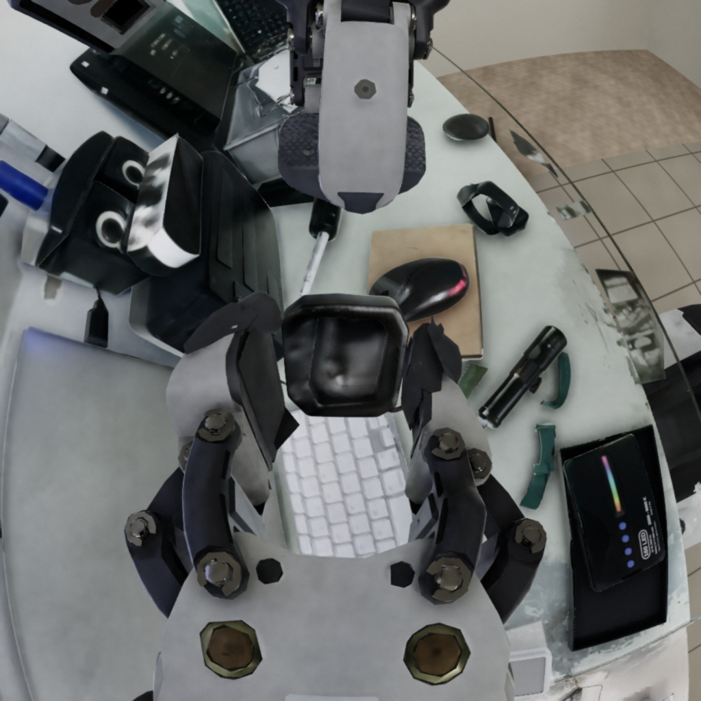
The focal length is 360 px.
The rectangular block at <157, 208> lies at roughly 24.6 cm from the camera.
Looking through the camera, the green watch strap at <545, 466> is about 26.6 cm away.
Taking depth into account, the white marker at <13, 136> and the black rectangular box at <610, 555> are 60.6 cm apart.
From where the picture was taken, the spot at pixel <291, 575> is about 6.1 cm away.
From the viewpoint of this photo, the spot at pixel <215, 526> is 6.0 cm away.
